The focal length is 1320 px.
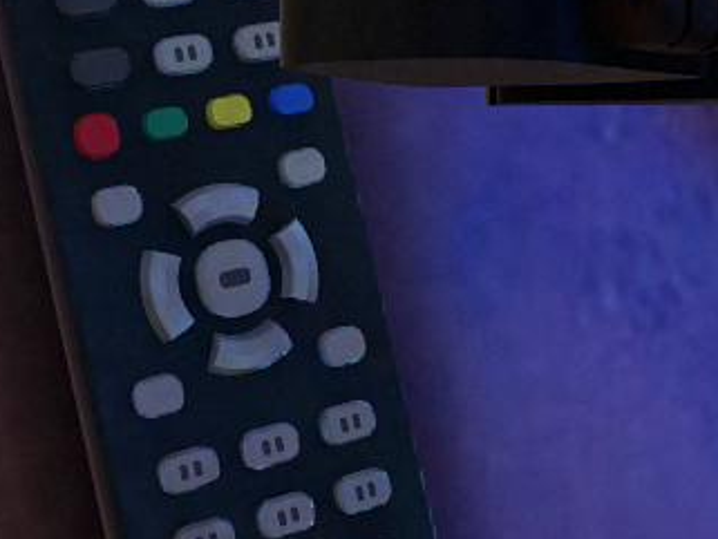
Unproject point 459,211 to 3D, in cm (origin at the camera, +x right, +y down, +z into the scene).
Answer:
(1.6, -1.0, 22.0)

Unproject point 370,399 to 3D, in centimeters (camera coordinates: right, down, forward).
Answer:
(0.1, 1.8, 19.1)

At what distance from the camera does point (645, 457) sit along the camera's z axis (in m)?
0.234

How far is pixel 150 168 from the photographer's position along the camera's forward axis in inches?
7.00

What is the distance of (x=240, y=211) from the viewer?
0.595 ft

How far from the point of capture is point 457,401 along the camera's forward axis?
0.217 m

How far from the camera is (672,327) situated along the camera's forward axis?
238mm

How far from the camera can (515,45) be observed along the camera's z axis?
4.7cm

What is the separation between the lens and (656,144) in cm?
23.9

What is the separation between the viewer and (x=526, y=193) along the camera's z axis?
226 mm

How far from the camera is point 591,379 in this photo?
0.230 meters
